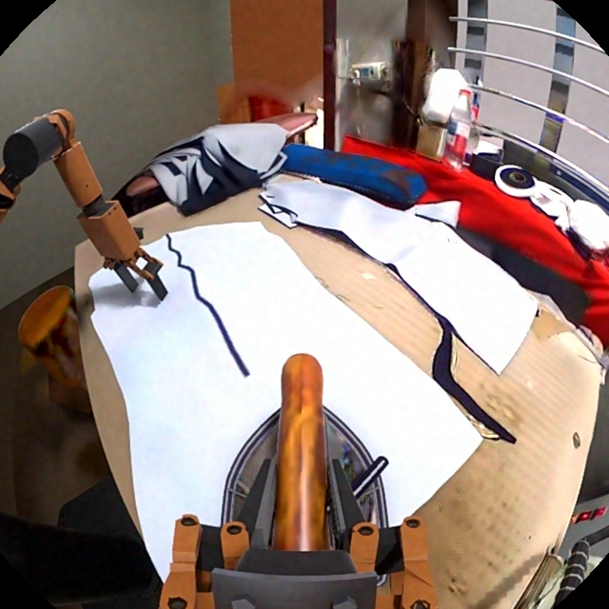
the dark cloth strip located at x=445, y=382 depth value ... 314 mm
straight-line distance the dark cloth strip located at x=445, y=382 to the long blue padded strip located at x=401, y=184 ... 530 mm
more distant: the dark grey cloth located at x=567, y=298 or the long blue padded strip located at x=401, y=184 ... the long blue padded strip
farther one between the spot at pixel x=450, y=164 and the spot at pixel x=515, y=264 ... the spot at pixel x=450, y=164
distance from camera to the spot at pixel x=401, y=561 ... 68 mm
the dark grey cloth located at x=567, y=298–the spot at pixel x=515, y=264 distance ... 147 mm
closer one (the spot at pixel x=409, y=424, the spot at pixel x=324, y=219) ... the spot at pixel x=409, y=424
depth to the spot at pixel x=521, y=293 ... 430 mm
